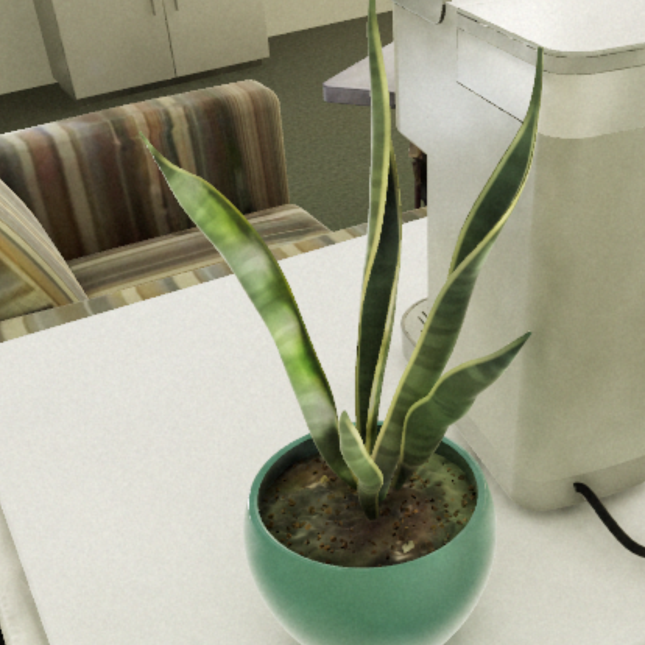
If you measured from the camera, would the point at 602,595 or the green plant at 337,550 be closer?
Should be the green plant at 337,550.
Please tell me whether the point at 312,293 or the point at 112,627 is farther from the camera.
The point at 312,293 is more distant.
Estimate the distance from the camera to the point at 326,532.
Its depth is about 18.6 inches.
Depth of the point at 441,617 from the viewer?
It's about 17.4 inches away.
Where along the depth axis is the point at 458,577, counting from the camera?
The depth is 17.2 inches.
